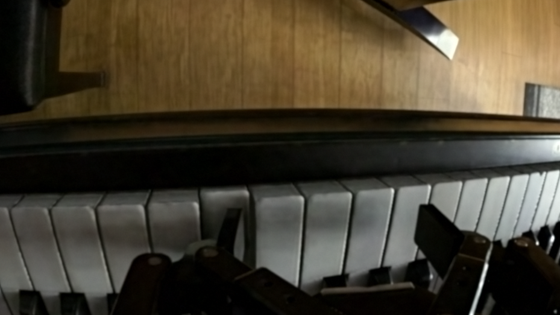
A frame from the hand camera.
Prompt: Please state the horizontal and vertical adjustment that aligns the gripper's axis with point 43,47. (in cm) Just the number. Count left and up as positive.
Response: 34.1, 12.5

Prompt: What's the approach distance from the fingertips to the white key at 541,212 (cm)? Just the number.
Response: 2.6

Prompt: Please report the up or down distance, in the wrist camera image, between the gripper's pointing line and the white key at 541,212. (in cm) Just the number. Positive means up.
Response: -2.0

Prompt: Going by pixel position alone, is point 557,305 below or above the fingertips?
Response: below

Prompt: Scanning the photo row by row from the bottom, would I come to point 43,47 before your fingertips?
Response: no

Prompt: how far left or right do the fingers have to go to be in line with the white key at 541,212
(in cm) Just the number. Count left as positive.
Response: -17.9

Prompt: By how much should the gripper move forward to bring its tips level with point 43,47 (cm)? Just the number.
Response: 24.6

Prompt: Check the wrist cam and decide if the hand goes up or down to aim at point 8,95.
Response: up

